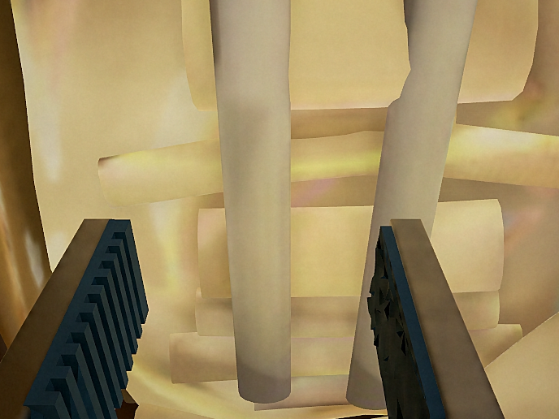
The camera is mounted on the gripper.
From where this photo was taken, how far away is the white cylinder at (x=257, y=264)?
around 13.6 cm
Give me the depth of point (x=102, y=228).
around 9.7 cm
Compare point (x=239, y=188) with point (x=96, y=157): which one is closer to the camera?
point (x=239, y=188)
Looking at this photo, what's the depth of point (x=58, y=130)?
around 15.8 cm
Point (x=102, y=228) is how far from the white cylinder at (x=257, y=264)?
around 4.8 cm
